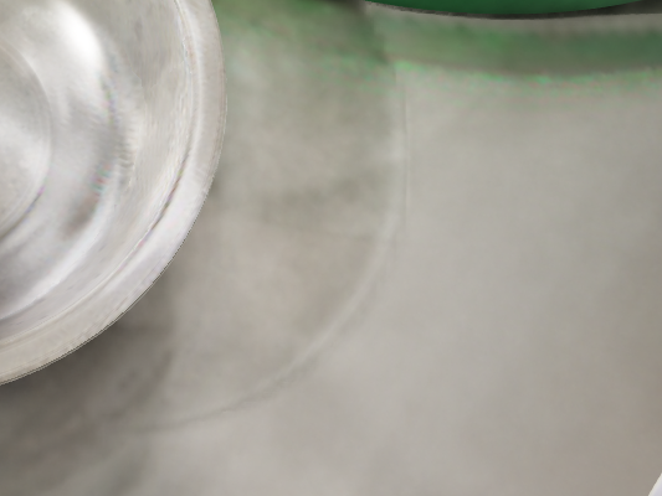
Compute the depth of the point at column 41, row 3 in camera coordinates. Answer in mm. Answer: The point at column 41, row 3 sits about 422 mm away.
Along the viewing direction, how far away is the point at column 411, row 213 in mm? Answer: 439 mm.
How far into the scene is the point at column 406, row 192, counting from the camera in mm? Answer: Estimated at 441 mm.
